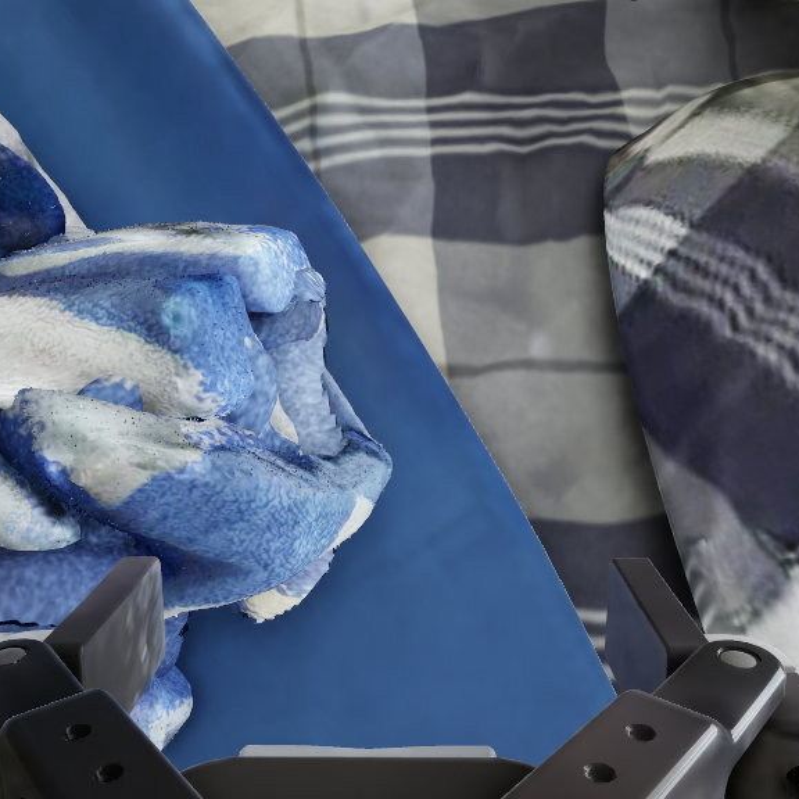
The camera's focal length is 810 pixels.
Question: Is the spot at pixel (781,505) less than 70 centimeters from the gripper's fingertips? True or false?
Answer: true

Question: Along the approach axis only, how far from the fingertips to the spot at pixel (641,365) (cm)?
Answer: 25.1 centimeters

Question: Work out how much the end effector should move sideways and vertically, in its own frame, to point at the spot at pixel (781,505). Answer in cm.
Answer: right 17.4 centimeters, down 5.1 centimeters

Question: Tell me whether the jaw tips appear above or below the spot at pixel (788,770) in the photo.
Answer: above

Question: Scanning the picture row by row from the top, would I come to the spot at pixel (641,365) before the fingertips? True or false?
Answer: true

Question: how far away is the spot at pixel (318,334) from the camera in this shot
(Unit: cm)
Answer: 35.1 centimeters

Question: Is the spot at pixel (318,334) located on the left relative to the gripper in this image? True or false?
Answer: true

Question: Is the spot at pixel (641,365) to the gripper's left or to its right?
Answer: right

